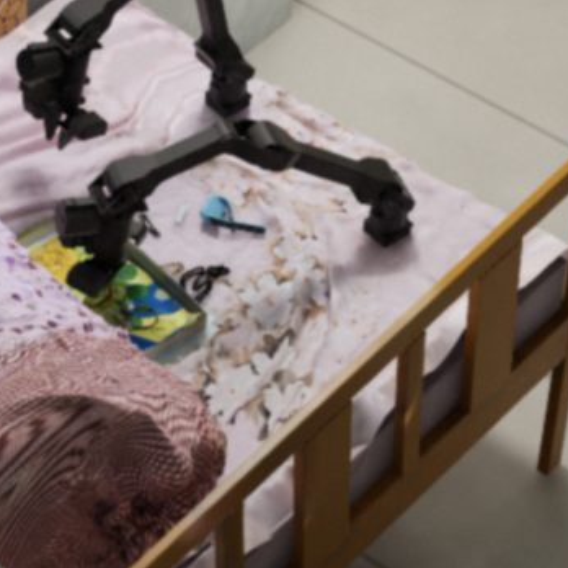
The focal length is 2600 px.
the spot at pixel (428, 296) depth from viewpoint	13.7 ft
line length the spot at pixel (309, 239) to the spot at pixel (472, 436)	1.5 ft
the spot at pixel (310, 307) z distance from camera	14.7 ft
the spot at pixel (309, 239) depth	15.1 ft
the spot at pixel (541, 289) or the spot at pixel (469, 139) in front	The spot at pixel (541, 289)
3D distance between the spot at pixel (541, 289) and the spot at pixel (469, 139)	3.8 ft
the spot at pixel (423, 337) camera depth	13.8 ft
